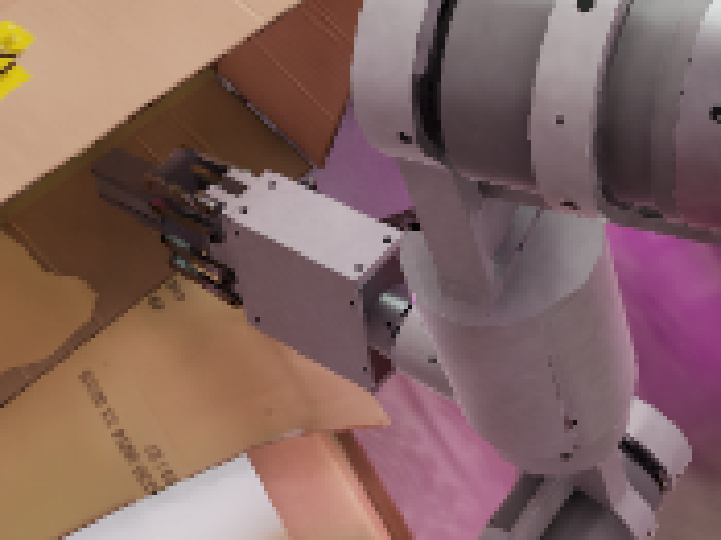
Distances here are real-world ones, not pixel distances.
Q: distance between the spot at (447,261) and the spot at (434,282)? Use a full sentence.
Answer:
The spot at (447,261) and the spot at (434,282) are 2.1 centimeters apart.
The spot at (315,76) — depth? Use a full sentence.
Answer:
The spot at (315,76) sits 89.9 centimeters from the camera.
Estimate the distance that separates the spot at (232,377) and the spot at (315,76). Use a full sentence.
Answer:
The Euclidean distance from the spot at (232,377) to the spot at (315,76) measures 20.3 centimeters.
